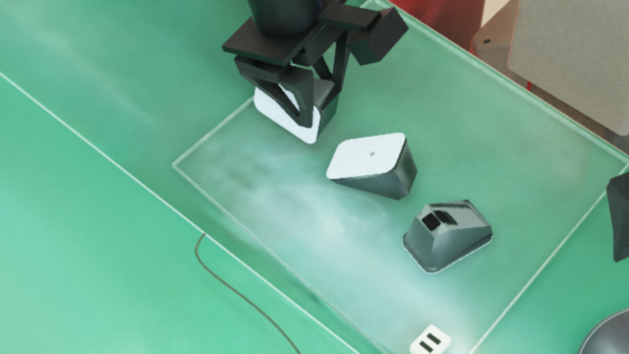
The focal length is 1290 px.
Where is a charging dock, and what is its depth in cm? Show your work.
Location: (368, 167)
Edge pixels: (336, 149), (417, 171)
Apparent span = √((417 - 336)² + (171 - 149)²) = 84 px
Real span ≈ 7.3 cm
Distance from the camera = focal length · real span / apparent span = 1290 · 7.3 / 84 = 112.1 cm
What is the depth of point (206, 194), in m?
1.103
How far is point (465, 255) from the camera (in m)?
1.063
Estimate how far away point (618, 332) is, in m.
0.986
